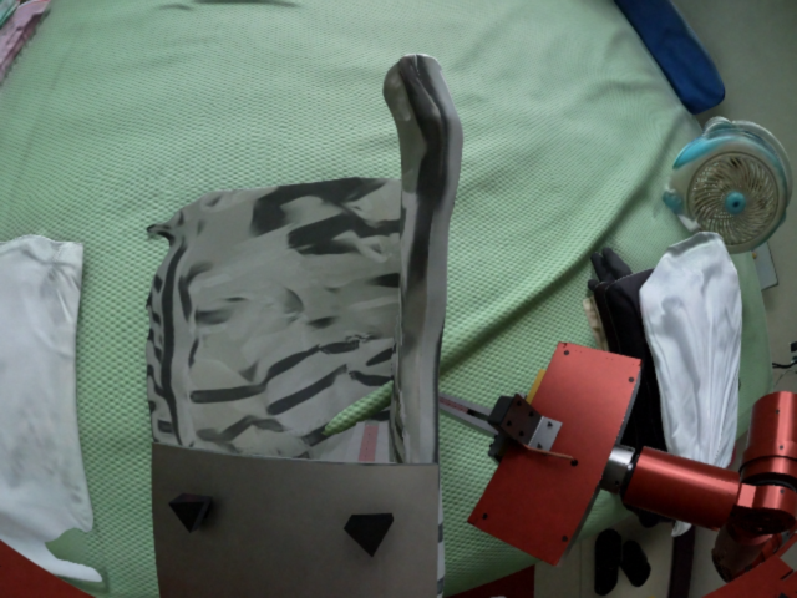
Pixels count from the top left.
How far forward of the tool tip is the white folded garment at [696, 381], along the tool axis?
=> Still 177 mm.
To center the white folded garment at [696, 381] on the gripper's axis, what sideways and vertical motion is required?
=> Move the gripper 343 mm right and 52 mm down.
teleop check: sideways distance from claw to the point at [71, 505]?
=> That's 305 mm left.
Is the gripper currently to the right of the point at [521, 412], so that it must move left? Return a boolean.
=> false
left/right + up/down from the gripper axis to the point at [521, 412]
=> The sideways and vertical offset from the gripper's axis to the point at [521, 412] is 97 mm right and 32 mm down.
